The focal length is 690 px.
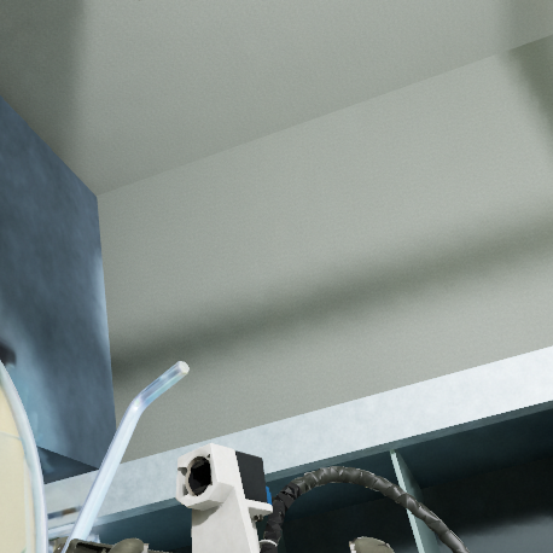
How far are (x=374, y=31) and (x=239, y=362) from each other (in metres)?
0.778

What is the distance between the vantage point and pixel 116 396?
1.542 metres

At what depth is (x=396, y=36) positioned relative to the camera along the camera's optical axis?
1.529m

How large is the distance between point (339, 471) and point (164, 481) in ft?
1.523

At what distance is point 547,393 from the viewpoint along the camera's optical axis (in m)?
0.792

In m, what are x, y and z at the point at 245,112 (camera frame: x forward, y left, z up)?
(1.642, 0.074, 0.393)

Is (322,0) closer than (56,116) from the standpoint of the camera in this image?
Yes

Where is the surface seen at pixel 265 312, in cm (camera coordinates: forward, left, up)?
(153.0, 2.6, -7.8)

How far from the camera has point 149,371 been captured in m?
1.546

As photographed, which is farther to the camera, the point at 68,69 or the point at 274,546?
the point at 68,69

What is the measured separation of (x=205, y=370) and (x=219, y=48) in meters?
0.692

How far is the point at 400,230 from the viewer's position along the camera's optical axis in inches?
60.07

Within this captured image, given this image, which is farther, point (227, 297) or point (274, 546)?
point (227, 297)

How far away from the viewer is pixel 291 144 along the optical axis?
66.96 inches

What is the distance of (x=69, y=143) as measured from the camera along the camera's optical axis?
160.4 cm

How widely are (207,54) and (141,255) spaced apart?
1.684ft

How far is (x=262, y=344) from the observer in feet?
4.921
